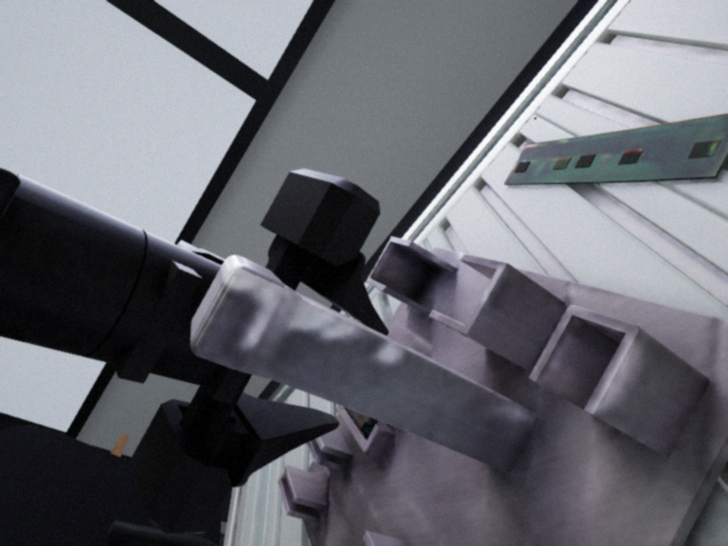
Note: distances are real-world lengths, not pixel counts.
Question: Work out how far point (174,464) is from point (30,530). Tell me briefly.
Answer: Looks like 122.6 cm.

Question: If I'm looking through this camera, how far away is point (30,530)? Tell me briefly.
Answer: 106.7 cm from the camera.

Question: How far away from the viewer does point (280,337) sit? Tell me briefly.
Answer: The depth is 14.3 cm.

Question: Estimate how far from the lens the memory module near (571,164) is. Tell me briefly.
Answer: 25.7 cm from the camera.

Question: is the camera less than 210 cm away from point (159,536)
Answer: Yes.

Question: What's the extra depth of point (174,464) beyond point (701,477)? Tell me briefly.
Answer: Roughly 7.3 cm.

